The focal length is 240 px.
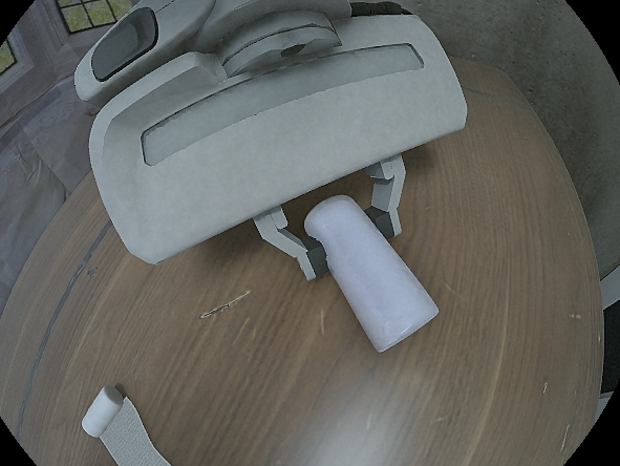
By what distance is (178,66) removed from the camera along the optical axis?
2.52 inches

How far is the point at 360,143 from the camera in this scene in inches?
3.98

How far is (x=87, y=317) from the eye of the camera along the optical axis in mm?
145

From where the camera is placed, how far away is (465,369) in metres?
0.094

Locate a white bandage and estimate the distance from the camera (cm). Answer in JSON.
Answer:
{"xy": [112, 416], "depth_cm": 8.9}

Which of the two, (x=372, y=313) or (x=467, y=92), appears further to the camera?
(x=467, y=92)

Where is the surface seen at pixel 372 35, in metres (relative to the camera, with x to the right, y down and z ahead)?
(0.031, -0.095, 0.087)

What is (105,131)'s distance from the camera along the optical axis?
65mm

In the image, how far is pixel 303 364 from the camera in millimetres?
113

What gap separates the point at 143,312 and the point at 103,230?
14.8cm

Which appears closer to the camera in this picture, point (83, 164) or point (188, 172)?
point (188, 172)

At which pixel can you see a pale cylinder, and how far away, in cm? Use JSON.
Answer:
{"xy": [343, 223], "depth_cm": 12.3}

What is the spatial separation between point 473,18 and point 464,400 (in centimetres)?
61.5

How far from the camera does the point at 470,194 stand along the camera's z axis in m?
0.157

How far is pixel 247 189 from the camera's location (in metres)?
0.094

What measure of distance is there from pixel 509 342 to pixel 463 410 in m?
0.046

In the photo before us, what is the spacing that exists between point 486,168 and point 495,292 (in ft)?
0.382

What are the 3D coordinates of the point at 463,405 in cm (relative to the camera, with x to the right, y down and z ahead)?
(7.9, 8.7, 8.4)

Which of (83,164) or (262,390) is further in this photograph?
(83,164)
